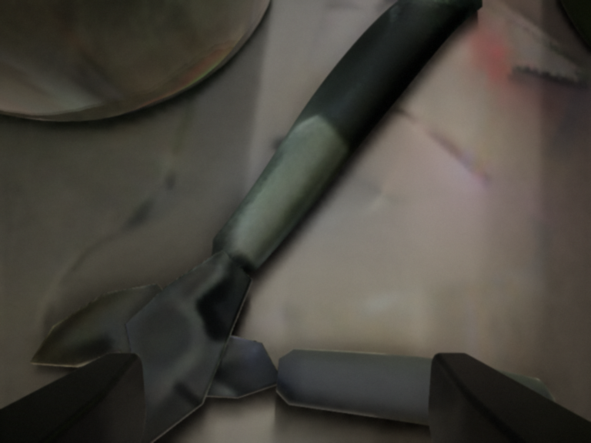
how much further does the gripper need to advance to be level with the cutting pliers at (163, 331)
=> The cutting pliers at (163, 331) are 41 millimeters ahead.
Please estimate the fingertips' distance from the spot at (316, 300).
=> The spot at (316, 300) is 54 millimeters away.
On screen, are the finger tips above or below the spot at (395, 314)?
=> The finger tips appear below the spot at (395, 314) in the image.
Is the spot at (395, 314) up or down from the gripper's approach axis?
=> In gripper coordinates, pointing straight at the spot at (395, 314) requires the gripper to move down.
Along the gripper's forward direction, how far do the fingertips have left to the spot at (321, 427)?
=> Close to 37 millimeters.
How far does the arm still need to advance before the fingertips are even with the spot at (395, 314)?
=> 51 millimeters in the pointing direction.
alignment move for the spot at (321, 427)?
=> Shift it 7 millimeters to the right and 32 millimeters down.
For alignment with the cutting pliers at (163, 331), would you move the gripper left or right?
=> That's left.
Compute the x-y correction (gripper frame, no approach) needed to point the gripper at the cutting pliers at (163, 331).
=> In the end effector's frame, pointing the fingers straight at the cutting pliers at (163, 331) calls for a shift of 26 millimeters to the left and 12 millimeters down.
